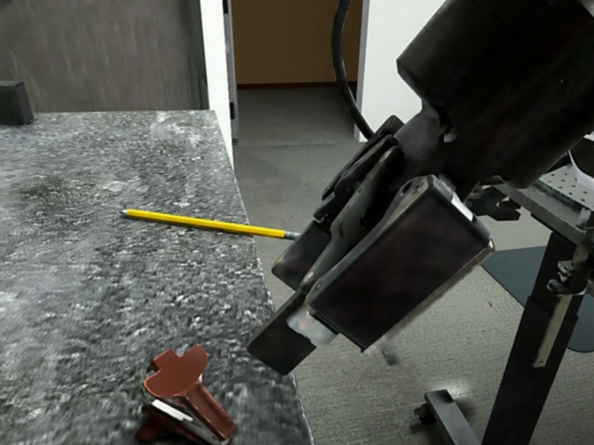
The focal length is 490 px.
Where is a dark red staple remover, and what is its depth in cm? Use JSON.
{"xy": [172, 370], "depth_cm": 24.0}
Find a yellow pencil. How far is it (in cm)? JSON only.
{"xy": [217, 226], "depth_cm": 45.5}
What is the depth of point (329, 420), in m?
1.387
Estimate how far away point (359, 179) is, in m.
0.228
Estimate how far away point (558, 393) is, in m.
1.521
